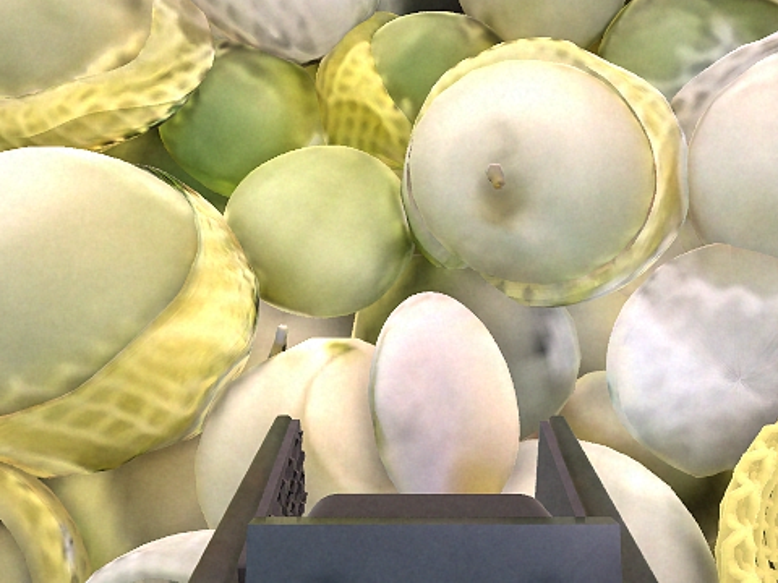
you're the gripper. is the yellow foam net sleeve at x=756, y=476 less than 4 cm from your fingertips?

no

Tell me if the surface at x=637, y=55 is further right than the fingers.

yes

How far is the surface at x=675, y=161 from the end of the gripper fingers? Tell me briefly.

approx 14.0 cm

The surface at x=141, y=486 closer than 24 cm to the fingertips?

yes

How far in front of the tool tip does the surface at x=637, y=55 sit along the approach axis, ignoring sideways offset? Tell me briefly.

Roughly 14.0 cm.

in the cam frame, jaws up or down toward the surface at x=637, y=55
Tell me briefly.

Should be up.

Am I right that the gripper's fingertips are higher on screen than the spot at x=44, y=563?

Yes.

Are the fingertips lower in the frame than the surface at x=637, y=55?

Yes.

